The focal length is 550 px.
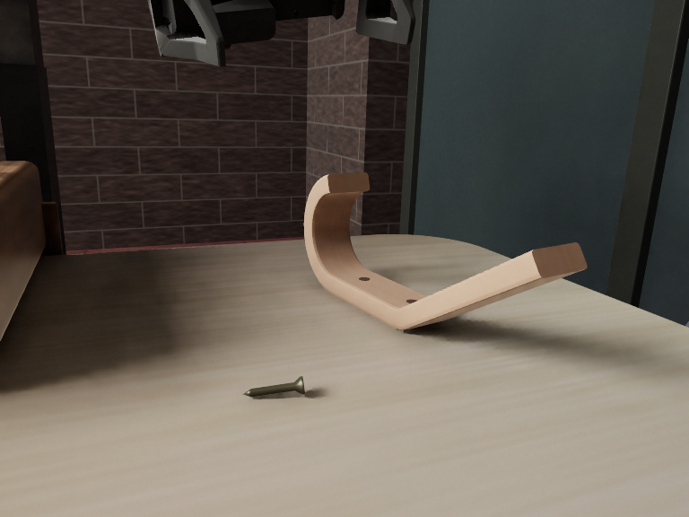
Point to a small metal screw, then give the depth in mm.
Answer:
(278, 388), 180 mm

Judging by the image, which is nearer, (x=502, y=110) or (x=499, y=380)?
(x=499, y=380)

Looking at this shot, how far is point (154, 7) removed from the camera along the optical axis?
0.302m

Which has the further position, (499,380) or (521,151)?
(521,151)

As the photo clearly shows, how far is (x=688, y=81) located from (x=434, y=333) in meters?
0.942

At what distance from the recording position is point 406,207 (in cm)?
183.5

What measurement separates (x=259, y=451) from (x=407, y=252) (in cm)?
23.1

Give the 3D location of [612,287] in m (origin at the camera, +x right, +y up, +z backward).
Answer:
(0.525, -0.057, -1.078)

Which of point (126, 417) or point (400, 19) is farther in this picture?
point (400, 19)

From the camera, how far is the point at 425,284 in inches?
11.84

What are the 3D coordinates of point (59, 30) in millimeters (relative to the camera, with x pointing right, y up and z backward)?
(-976, 782, -1882)

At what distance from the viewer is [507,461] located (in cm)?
15.2

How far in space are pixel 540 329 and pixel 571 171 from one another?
104.6 centimetres

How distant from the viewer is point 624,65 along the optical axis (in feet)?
3.424

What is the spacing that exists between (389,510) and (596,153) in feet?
3.749

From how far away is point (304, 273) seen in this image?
31.5cm

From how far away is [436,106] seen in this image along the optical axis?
1.665 metres

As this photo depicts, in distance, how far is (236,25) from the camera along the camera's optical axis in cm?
33.1
